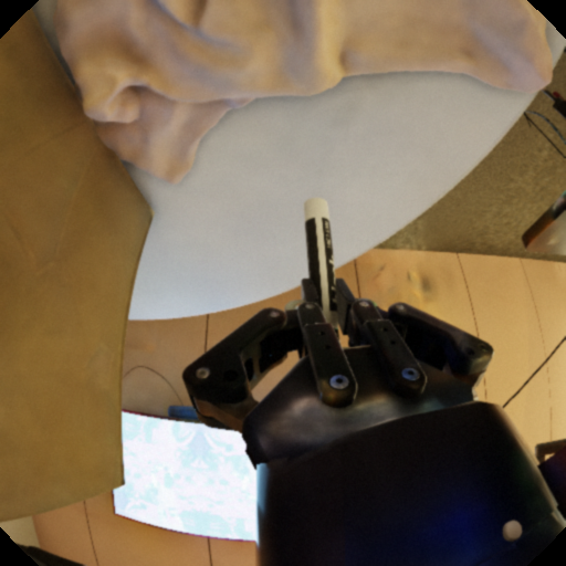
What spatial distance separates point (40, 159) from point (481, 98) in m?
0.295

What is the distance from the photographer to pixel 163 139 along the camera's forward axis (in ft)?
0.508

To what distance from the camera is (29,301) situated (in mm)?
92

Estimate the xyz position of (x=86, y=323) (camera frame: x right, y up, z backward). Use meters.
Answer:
(-0.135, -0.028, -0.140)

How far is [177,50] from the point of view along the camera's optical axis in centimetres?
8.8

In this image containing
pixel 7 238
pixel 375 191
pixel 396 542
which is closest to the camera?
pixel 396 542

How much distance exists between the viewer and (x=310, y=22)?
0.074 m

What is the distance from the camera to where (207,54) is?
0.300 feet

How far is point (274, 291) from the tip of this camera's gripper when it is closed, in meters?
0.272

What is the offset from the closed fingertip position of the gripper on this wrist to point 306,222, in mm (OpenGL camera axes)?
(-9, 47, -2)

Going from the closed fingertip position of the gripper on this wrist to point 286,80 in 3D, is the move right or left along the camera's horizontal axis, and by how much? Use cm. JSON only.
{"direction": "left", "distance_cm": 2.3}

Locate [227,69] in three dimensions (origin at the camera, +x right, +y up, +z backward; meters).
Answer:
(-0.029, 0.111, -0.099)

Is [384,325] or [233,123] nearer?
[384,325]

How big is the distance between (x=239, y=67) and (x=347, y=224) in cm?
20.0

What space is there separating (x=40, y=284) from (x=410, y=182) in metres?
0.293

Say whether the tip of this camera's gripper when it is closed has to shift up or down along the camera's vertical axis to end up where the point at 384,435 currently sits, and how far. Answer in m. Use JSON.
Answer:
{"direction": "down", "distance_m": 0.021}

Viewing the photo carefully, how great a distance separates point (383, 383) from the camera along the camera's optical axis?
0.078 metres

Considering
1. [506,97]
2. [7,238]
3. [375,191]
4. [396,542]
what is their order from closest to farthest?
[396,542]
[7,238]
[506,97]
[375,191]

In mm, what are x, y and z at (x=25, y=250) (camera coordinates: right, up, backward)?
(-140, 18, -89)

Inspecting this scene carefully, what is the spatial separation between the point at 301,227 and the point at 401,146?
0.450 feet

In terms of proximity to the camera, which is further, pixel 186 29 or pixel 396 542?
pixel 186 29

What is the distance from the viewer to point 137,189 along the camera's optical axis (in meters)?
0.204

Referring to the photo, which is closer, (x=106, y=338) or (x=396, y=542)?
(x=396, y=542)

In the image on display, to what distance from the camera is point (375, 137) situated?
165 millimetres

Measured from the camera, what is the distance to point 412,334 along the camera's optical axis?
121mm

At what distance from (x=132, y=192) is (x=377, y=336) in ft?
0.738

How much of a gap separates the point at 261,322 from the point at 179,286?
34.9 centimetres
